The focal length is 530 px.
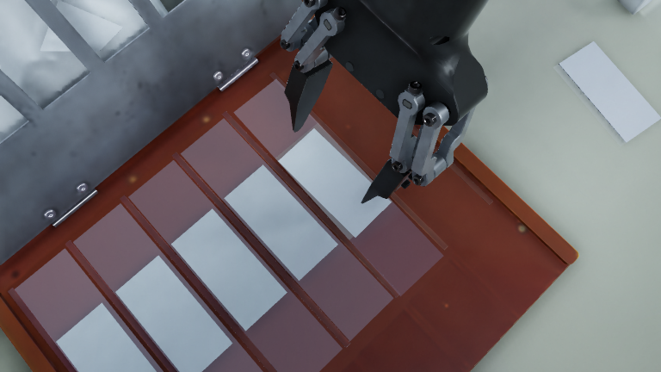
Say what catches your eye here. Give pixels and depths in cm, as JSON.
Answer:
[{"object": "translucent plastic film", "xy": [401, 237], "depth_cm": 35.4}, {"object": "white strip", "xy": [310, 158], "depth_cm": 36.7}, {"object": "slotted board", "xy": [38, 189], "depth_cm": 33.3}]

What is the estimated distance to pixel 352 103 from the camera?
15.04 inches

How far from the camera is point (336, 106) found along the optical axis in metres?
0.381

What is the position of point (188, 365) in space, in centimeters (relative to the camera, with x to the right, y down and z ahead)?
(-8.9, 11.2, 33.0)

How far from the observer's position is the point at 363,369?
334 mm

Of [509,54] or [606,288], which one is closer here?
[606,288]

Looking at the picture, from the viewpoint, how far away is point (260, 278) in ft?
1.131

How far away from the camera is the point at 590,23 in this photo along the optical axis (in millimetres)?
417

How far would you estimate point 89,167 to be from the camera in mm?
347

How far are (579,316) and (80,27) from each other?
381mm

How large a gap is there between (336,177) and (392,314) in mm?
99

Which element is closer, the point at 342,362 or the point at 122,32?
the point at 342,362

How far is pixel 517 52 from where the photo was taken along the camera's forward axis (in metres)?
0.409

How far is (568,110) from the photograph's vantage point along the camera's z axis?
0.397 m

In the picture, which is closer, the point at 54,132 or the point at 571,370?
the point at 54,132

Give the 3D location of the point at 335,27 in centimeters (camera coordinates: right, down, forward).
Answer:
(0.2, -7.1, 23.7)

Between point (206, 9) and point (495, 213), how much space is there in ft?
0.778

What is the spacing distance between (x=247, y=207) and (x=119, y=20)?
0.502ft
